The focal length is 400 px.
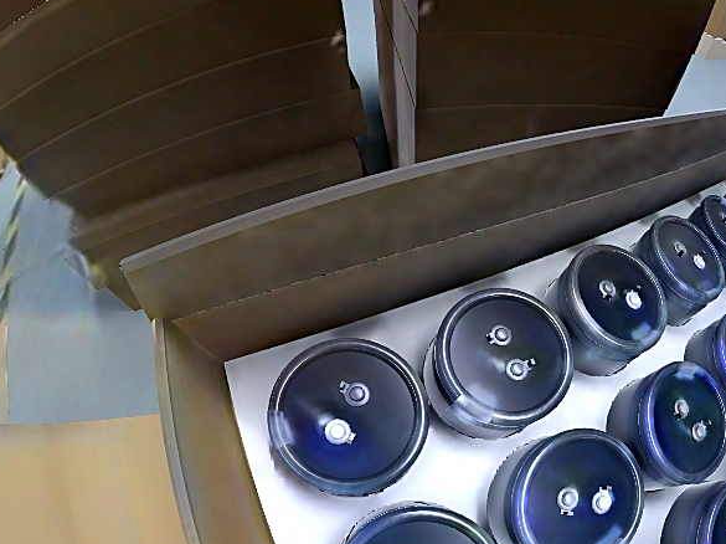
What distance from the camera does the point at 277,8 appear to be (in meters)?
0.350

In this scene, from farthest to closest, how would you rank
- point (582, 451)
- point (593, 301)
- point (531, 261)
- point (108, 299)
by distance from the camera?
point (108, 299) > point (531, 261) > point (593, 301) > point (582, 451)

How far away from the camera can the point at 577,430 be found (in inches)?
3.24

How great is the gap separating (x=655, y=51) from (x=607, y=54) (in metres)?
0.061

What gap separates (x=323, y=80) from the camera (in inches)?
17.44

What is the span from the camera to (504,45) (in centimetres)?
28.6

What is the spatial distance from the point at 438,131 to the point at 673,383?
33.1 cm

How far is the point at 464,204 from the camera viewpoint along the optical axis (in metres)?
0.084

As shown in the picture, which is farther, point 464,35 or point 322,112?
point 322,112

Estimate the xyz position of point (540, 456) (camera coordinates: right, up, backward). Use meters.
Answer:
(0.041, -0.043, -0.079)

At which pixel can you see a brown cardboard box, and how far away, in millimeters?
[211, 514], 66 millimeters

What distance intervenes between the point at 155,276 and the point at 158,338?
20mm

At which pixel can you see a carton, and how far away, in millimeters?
[217,108], 436 millimeters

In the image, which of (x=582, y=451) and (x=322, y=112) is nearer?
(x=582, y=451)

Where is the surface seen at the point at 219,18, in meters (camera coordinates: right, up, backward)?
(-0.156, 0.265, -0.341)

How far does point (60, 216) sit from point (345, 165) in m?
0.828

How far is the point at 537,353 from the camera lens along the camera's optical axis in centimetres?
9.5

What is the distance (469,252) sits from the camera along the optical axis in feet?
0.353

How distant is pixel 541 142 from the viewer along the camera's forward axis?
73 millimetres
